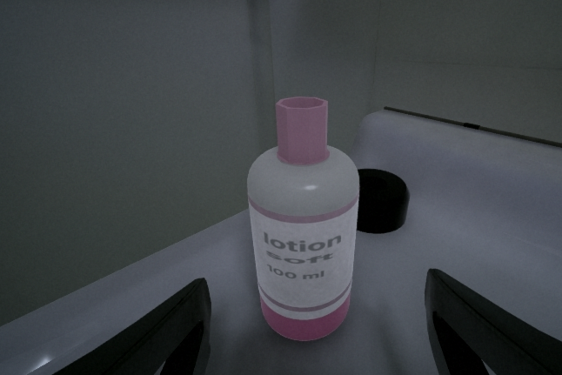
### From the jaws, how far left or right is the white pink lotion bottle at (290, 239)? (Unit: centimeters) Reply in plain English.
Looks like 0.9 centimeters left.

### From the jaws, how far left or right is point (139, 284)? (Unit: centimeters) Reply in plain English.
Looks like 8.5 centimeters left.

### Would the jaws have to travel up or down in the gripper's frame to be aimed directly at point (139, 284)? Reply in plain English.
Shift down.

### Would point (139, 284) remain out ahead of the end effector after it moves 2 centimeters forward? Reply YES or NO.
YES

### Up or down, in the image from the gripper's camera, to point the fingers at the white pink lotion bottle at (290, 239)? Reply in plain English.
Nudge it up.

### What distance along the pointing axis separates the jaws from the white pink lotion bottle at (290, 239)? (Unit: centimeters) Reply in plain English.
Still 1.0 centimeters.

